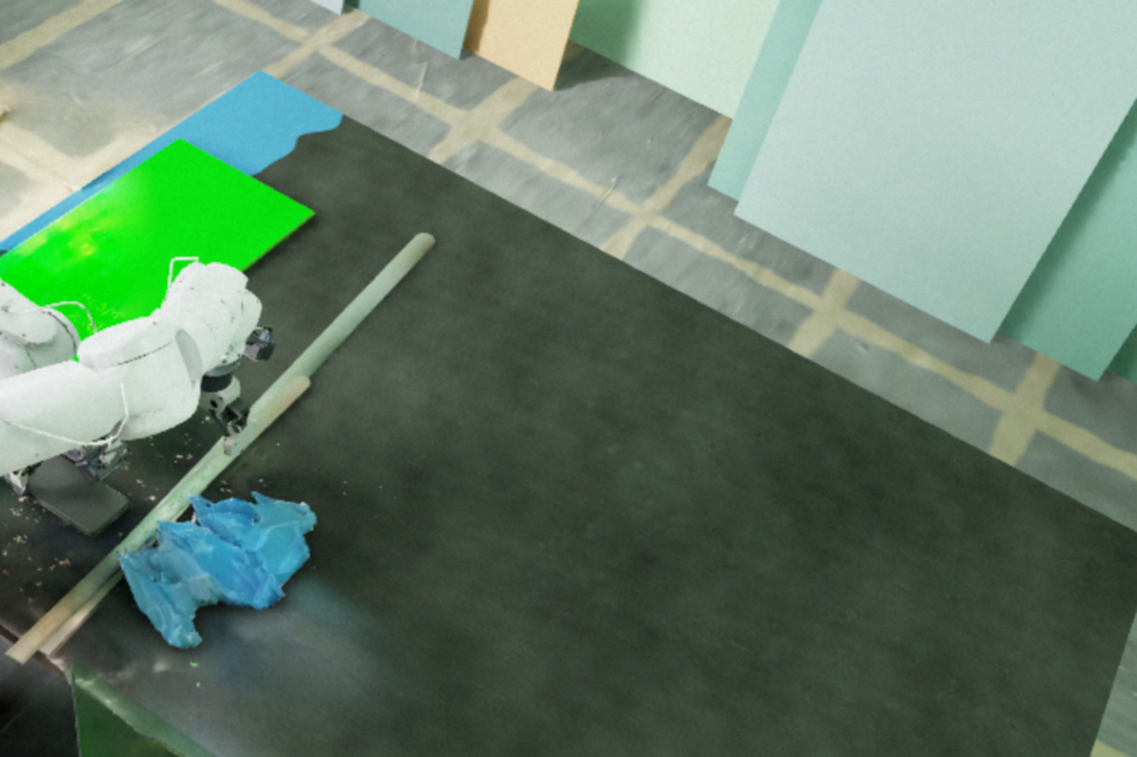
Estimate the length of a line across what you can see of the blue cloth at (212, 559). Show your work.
True size ≈ 28.5 cm
Opposite edges: (135, 600), (309, 509)
Apparent size = √((309 - 135)² + (600 - 509)²) = 196 px
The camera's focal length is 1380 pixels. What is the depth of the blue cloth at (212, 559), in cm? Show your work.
Distance from the camera = focal length × true size / apparent size = 1380 × 28.5 / 196 = 200.7 cm
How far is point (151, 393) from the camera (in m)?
1.43
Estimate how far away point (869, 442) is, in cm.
229.7
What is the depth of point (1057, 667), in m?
2.05
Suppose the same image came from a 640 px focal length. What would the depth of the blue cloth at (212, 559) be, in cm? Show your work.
Distance from the camera = focal length × true size / apparent size = 640 × 28.5 / 196 = 93.1 cm
